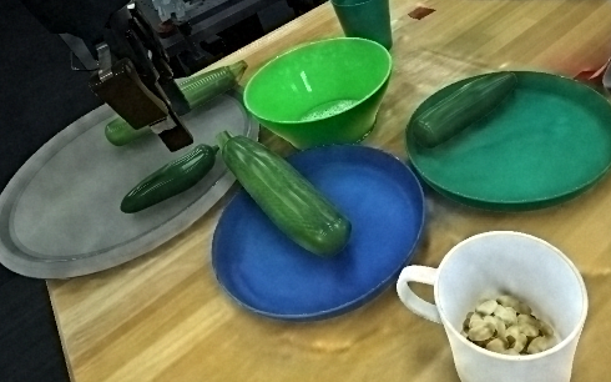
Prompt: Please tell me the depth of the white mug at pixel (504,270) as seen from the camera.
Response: ~27.3 cm.

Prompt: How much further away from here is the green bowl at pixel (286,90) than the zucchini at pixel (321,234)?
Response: ~17.7 cm.

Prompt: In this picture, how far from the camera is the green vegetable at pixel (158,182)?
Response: ~48.3 cm.

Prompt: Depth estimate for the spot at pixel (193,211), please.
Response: ~46.5 cm.

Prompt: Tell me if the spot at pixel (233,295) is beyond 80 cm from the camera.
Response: Nope.

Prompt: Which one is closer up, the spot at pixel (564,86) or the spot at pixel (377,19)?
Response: The spot at pixel (564,86).

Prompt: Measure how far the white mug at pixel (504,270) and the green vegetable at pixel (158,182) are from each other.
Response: ~34.3 cm.

